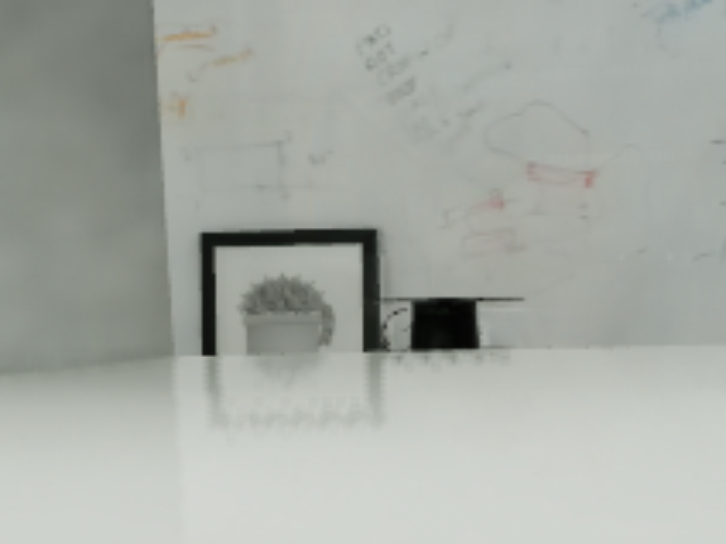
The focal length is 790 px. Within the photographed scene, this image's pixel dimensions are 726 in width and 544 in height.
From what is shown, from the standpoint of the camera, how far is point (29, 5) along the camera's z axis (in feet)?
1.050

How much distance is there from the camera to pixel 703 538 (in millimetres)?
49

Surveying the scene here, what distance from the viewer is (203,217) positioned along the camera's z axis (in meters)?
1.284

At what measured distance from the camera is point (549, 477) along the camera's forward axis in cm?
7.2

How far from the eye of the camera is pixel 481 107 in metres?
1.165

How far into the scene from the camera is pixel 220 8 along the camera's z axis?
50.67 inches

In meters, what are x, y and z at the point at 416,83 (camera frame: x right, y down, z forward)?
(0.097, -0.267, 1.195)

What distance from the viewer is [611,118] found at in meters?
1.107

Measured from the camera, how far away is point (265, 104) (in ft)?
4.139

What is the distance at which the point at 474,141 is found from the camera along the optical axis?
3.825 ft
